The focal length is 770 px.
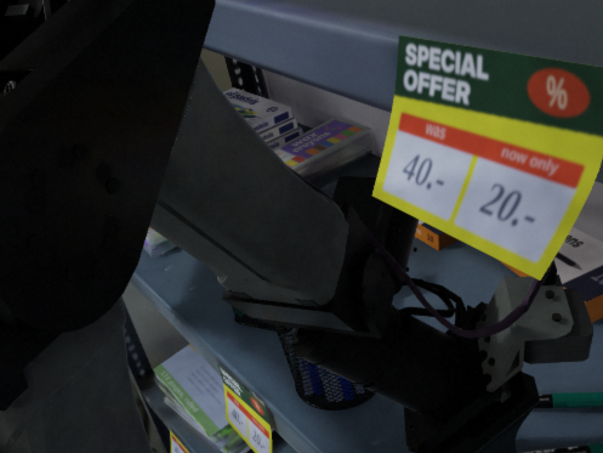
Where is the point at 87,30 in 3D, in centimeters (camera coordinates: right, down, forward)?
(-5.8, -5.3, 21.0)

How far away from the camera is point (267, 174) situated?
34.0cm

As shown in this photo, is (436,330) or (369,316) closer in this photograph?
(369,316)

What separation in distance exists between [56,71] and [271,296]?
22.5 cm

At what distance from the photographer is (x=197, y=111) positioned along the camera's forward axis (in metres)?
0.277

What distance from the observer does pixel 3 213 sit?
18.1 centimetres

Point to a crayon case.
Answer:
[317, 141]

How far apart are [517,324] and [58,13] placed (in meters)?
0.334

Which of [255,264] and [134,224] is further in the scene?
[255,264]

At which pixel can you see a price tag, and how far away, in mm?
[243,408], 754 mm

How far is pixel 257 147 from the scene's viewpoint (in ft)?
1.087

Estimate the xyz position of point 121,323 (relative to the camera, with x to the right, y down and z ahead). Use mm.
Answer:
(-58, 31, 248)

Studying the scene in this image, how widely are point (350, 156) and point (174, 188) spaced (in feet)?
2.657

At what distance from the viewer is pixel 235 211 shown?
31.8 centimetres

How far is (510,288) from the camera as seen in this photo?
19.25 inches

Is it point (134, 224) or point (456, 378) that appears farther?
point (456, 378)

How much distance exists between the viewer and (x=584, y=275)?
2.401 feet

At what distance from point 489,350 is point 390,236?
9.8 cm

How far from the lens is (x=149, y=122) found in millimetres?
229

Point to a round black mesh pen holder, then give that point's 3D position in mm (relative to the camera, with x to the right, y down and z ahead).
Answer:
(300,388), at (-1, 144, 686)
